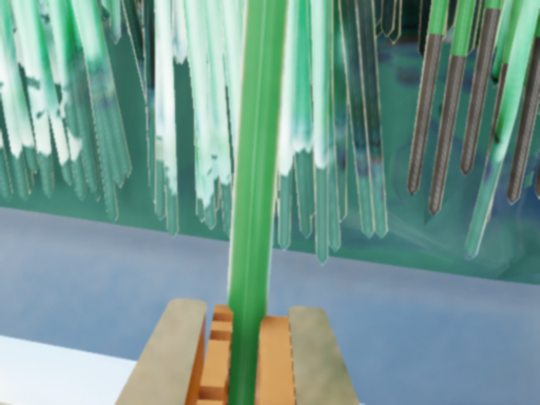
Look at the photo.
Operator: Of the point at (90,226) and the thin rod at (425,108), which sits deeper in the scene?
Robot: the point at (90,226)
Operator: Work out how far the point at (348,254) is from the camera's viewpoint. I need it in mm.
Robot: 159mm
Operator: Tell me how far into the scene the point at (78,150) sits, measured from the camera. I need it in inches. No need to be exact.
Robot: 6in
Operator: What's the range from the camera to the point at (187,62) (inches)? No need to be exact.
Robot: 7in
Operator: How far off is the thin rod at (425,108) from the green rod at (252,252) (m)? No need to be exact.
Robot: 0.09m
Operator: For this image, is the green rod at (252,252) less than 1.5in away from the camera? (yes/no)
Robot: no
